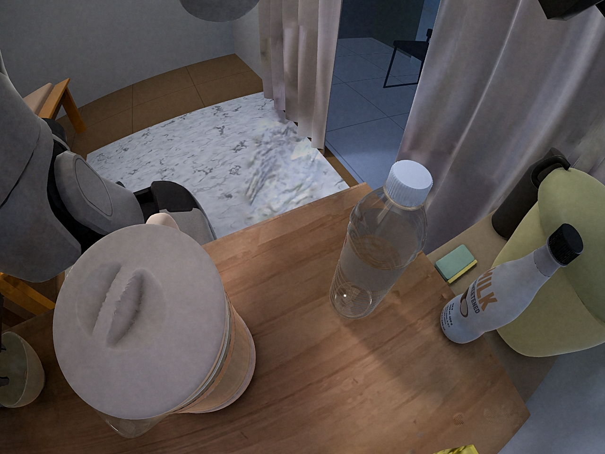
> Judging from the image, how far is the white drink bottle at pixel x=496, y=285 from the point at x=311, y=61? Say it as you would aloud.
One thousand four hundred thirteen millimetres
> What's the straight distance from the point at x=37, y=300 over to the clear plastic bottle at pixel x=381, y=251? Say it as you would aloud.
One thousand two hundred eighty-seven millimetres
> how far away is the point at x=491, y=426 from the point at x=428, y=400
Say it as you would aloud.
One hundred fifteen millimetres
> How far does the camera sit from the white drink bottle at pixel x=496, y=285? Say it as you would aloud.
Two hundred thirty-five millimetres
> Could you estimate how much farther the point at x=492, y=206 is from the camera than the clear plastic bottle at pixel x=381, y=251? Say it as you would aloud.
Four hundred forty-nine millimetres
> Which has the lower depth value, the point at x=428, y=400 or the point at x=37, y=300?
The point at x=428, y=400
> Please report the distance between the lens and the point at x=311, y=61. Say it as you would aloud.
One thousand two hundred ninety-three millimetres
